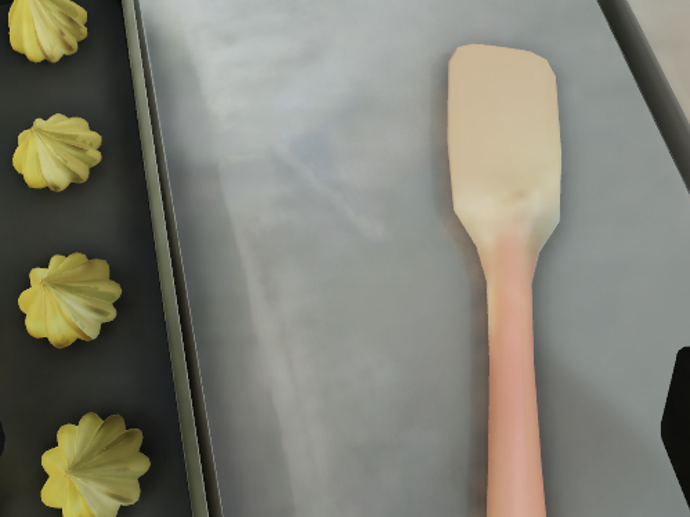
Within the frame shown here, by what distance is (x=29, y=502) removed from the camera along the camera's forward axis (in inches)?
7.67

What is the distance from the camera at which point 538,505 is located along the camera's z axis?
7.35 inches

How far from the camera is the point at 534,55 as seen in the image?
0.248 meters

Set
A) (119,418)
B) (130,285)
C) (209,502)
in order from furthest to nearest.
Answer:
(130,285) > (119,418) > (209,502)

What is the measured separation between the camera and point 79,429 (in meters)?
0.187

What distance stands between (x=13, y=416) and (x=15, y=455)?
0.013 meters

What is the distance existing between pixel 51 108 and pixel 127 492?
0.532 ft

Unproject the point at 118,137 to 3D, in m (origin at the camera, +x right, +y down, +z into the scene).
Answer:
(-0.095, -0.052, 0.239)

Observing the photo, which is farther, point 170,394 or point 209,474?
point 170,394

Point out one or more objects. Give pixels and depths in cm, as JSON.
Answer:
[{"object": "spatula", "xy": [523, 104], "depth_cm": 23.7}, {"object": "yellow dough flower", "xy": [47, 15], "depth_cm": 23.9}]

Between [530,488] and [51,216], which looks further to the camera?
[51,216]

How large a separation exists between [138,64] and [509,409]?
18.6 cm

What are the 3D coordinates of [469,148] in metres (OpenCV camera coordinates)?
(0.052, -0.046, 0.228)

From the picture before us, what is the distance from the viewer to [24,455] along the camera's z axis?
0.200m

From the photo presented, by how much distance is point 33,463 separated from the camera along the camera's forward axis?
0.652 ft

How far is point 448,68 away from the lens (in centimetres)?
24.3

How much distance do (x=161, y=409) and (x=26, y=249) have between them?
8.5 cm

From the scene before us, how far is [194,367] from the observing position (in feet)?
0.603
